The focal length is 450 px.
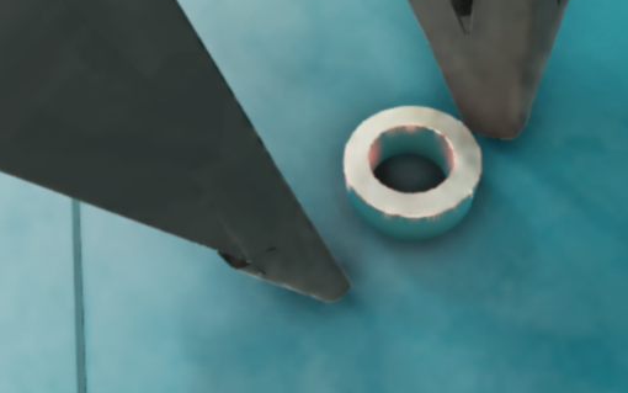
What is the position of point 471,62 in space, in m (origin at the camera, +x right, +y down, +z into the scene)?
(0.030, -0.026, 0.088)

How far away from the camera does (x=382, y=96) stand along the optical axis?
108mm

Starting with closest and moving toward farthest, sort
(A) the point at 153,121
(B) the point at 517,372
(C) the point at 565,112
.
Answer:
(A) the point at 153,121 < (B) the point at 517,372 < (C) the point at 565,112

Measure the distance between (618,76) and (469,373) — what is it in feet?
0.236

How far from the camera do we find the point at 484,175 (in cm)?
9.5

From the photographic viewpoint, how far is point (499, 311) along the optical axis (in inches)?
3.22

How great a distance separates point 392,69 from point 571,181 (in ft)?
0.151

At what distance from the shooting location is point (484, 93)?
9.0 centimetres

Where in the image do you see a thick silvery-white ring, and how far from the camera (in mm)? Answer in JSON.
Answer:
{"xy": [458, 194], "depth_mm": 81}

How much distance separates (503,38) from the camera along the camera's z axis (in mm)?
79

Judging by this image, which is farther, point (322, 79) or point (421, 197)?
point (322, 79)

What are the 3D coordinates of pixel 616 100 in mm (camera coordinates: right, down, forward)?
(63, -20, 99)

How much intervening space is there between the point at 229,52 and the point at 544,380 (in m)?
0.103

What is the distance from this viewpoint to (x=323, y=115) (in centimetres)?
10.8

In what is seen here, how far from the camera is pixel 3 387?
0.280ft

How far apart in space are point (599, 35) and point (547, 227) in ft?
0.172

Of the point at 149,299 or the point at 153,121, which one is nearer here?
the point at 153,121

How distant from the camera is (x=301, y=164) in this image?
0.102m
